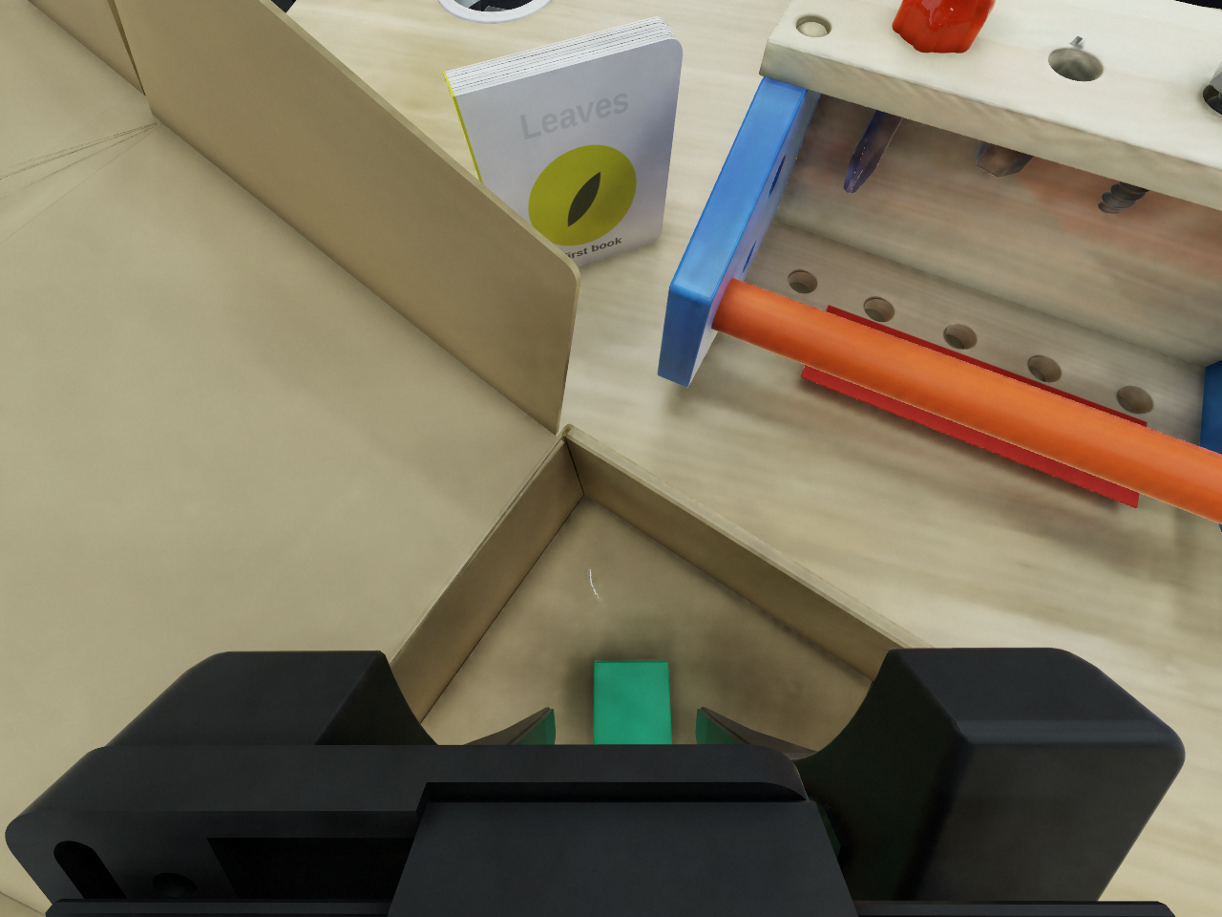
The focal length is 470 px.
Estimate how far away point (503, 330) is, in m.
0.12
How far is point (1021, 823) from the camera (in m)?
0.04
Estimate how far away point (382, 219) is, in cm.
11.0
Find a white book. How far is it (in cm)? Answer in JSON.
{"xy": [609, 122], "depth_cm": 19.1}
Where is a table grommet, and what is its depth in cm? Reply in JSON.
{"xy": [456, 7], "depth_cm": 34.1}
